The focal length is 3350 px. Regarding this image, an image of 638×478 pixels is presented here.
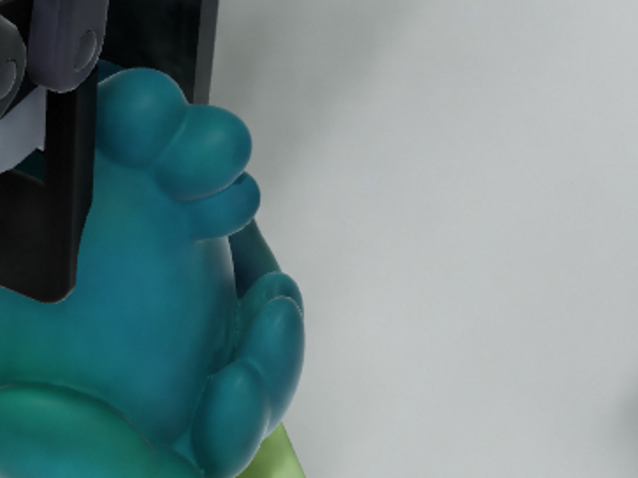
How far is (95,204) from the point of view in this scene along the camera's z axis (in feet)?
1.391

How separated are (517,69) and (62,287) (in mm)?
187

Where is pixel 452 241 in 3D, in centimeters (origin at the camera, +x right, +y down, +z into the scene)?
(2.3, 0.0, 57.9)

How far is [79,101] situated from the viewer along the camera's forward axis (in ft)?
1.342

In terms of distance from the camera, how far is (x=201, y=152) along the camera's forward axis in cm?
42.1

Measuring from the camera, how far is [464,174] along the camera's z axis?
0.586 meters

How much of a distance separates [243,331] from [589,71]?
0.509 ft

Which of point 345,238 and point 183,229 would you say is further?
point 345,238

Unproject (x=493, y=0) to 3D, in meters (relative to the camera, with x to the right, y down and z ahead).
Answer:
(0.031, -0.043, 0.604)

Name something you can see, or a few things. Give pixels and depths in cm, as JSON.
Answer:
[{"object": "teal toy", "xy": [7, 399], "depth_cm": 43.8}]

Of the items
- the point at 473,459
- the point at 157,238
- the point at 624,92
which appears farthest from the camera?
the point at 624,92

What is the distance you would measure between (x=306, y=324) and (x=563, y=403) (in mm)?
45

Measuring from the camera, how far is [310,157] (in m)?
0.585

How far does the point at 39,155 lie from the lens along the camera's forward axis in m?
0.424

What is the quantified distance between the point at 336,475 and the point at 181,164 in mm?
143

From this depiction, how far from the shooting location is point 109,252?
42.7cm

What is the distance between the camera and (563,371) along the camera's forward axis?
56.8cm
